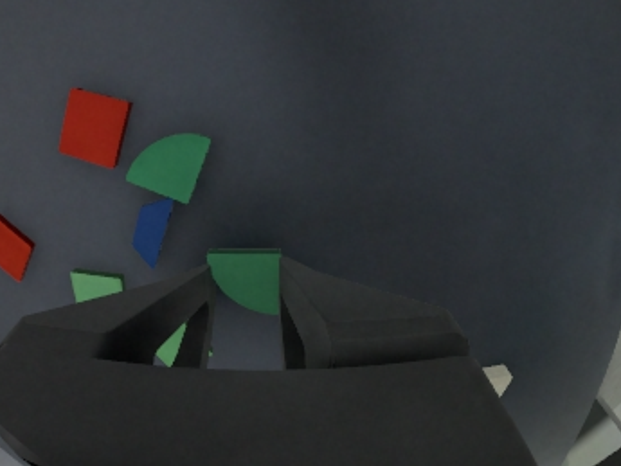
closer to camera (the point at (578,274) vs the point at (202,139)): The point at (202,139).
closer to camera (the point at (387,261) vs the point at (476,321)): The point at (387,261).
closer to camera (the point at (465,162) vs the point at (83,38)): The point at (83,38).
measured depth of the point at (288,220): 123 mm.
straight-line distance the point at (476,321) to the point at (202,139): 155 mm.
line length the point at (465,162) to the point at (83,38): 151 mm.
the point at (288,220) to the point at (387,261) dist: 45 mm.
